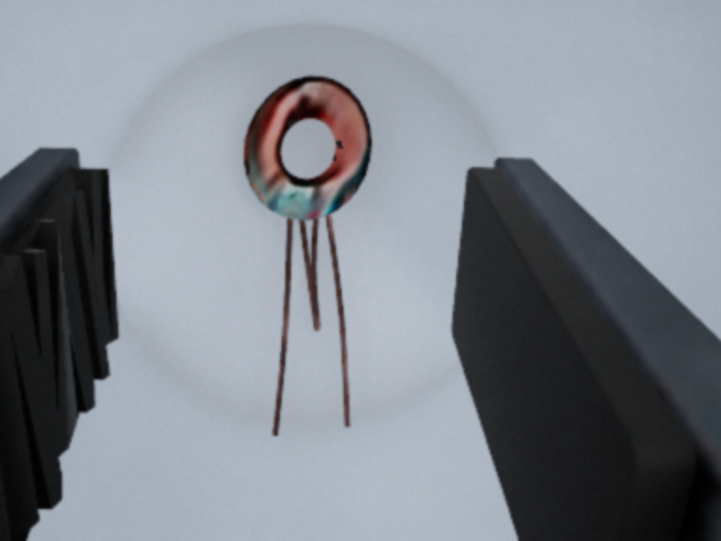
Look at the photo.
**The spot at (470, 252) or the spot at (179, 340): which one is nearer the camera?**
spot at (470, 252)

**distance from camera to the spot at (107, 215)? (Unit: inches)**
3.1

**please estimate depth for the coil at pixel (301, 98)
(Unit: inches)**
6.8

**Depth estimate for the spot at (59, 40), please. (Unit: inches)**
4.5

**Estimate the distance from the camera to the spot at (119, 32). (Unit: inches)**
5.1

